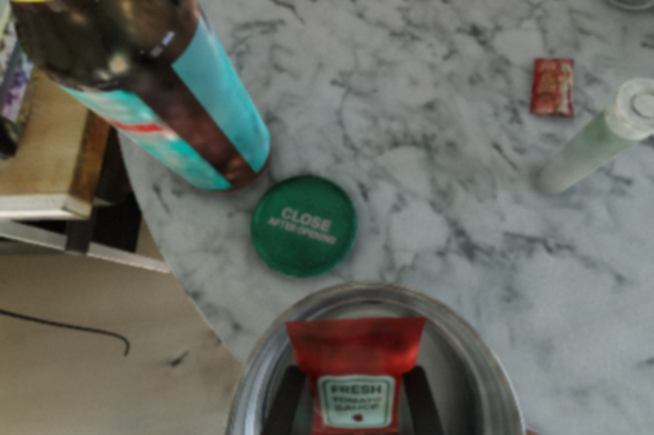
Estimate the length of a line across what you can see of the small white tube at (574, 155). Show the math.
Physical size: about 6.9 cm
Endpoints: (535, 181), (613, 131)
Size in pixels = sqrt((613 - 535)^2 + (181 - 131)^2) = 93 px
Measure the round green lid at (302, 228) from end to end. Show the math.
Physical size: about 8.6 cm
Endpoints: (266, 264), (342, 189)
Size in pixels = sqrt((342 - 266)^2 + (264 - 189)^2) = 107 px
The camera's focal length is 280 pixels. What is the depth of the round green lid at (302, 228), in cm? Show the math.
Depth = focal length * physical size / size in pixels = 280 * 8.6 / 107 = 22.5 cm
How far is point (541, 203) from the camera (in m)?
0.234
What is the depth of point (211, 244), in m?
0.233
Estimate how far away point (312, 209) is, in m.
0.232
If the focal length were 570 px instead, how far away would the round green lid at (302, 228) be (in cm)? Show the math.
Depth = focal length * physical size / size in pixels = 570 * 8.6 / 107 = 45.8 cm
